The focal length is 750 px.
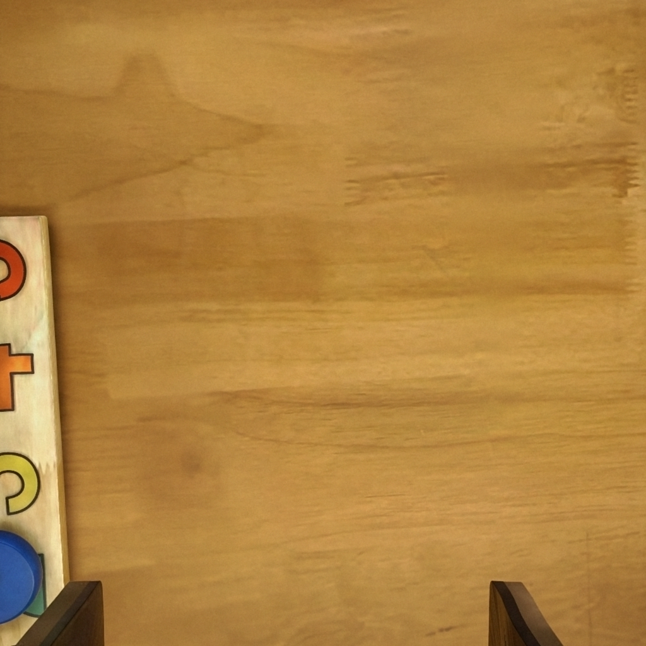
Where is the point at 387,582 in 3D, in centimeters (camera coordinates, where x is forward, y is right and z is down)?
(34.5, 3.0, 12.0)

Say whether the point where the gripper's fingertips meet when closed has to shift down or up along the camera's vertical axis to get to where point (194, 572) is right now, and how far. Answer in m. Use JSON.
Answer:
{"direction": "down", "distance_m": 0.047}

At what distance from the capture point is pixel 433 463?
13.49 inches

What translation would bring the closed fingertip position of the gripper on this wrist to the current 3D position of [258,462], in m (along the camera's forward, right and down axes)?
(0.158, -0.023, -0.003)

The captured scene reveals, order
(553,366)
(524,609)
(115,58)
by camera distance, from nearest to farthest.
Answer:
(524,609) < (115,58) < (553,366)

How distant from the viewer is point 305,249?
331 mm

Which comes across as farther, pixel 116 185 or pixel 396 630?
pixel 396 630

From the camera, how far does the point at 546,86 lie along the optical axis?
33.5 centimetres

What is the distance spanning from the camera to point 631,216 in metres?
0.343

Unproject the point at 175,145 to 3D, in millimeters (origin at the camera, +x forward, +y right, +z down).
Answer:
(322, -64, -77)

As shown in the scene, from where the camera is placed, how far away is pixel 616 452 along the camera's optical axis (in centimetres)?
35.0

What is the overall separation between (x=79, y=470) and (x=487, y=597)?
197 millimetres

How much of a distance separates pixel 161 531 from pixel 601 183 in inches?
9.99

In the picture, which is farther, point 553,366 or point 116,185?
point 553,366

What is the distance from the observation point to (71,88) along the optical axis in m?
0.317

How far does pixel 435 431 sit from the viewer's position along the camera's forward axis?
0.342 meters

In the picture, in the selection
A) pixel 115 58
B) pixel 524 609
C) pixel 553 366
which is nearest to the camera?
pixel 524 609

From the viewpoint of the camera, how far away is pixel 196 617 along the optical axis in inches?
13.29

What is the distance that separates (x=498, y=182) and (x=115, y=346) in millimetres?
185

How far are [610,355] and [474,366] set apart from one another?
0.065 metres

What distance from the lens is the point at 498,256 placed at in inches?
13.33

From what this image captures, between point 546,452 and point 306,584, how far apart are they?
127 millimetres

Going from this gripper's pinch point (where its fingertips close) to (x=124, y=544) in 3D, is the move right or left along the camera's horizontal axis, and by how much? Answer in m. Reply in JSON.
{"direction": "left", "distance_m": 0.083}

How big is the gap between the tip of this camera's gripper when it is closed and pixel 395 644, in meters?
0.193

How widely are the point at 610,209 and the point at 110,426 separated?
0.246 meters

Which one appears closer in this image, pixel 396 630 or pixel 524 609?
pixel 524 609

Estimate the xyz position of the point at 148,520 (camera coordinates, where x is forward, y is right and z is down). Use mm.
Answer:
(333, -78, 88)
